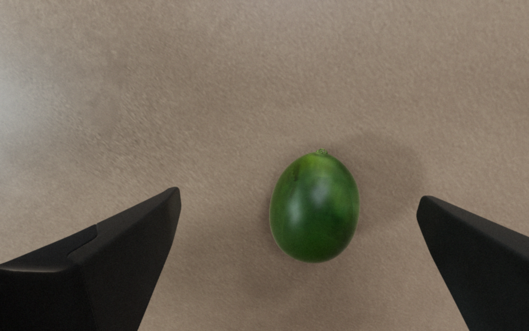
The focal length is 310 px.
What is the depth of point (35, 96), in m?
0.215
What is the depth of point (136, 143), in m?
0.225
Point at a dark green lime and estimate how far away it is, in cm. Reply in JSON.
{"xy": [312, 200], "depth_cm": 18.0}
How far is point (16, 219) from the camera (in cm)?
25.4
